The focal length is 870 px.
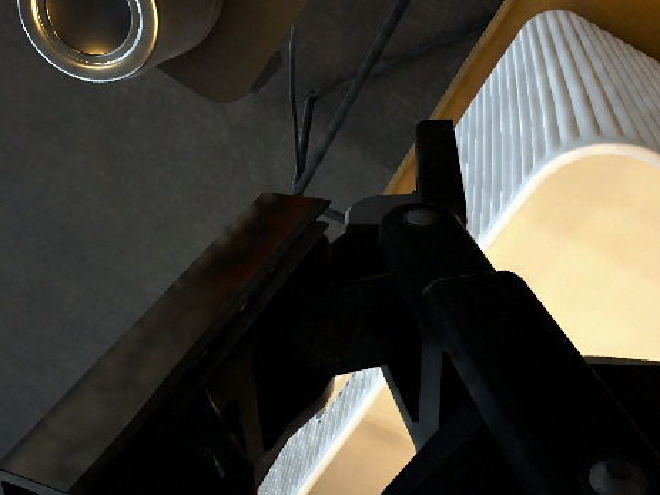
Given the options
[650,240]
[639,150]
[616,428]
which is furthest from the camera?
[650,240]

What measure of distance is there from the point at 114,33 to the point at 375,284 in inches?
10.29

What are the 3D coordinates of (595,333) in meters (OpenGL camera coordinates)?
(0.149, -0.048, -0.482)

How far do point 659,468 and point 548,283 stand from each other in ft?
1.318

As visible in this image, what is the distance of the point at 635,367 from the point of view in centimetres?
9.9

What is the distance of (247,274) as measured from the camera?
106mm

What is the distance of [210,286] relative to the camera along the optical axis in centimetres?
10.3

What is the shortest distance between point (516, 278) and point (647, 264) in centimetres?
38.1

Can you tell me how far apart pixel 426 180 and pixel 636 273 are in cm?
35.1

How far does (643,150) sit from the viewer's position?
0.250 m

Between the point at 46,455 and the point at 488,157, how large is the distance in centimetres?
27.0

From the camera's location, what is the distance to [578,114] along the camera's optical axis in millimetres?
279

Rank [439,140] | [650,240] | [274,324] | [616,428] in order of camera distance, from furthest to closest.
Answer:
[650,240]
[439,140]
[274,324]
[616,428]

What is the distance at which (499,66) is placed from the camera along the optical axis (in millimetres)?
388

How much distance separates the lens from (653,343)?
48.1cm

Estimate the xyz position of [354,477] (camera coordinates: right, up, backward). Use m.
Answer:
(0.014, -0.131, -0.495)

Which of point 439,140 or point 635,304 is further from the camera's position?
point 635,304

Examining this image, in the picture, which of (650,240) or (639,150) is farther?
(650,240)

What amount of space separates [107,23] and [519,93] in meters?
0.164

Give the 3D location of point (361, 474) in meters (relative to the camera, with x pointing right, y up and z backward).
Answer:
(0.018, -0.130, -0.499)

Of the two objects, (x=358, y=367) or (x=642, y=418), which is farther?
(x=358, y=367)

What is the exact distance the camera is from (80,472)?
0.258 ft

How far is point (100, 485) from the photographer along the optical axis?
0.262 ft
